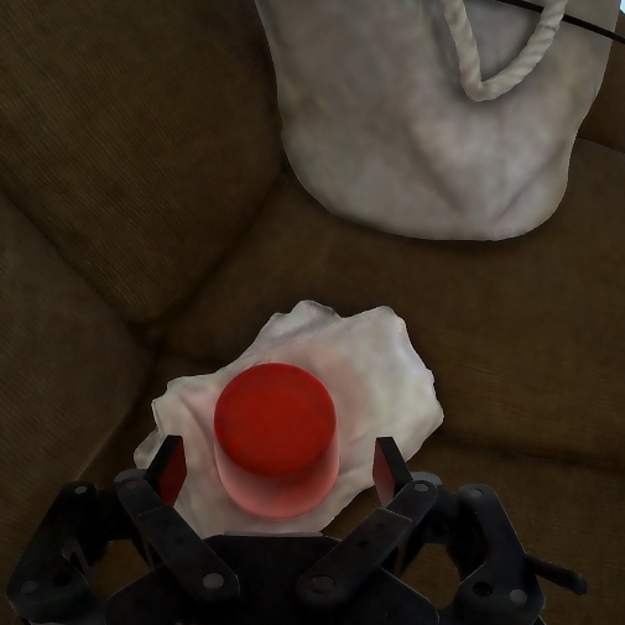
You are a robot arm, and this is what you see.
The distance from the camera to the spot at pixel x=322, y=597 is 7.3 cm.
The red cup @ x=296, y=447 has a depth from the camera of 16.2 cm.
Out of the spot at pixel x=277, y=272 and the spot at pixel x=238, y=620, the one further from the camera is the spot at pixel x=277, y=272.
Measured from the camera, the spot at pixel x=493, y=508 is 10.8 cm away.
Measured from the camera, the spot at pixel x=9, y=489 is 15.8 cm away.
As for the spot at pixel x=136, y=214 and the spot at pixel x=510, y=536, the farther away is the spot at pixel x=136, y=214.
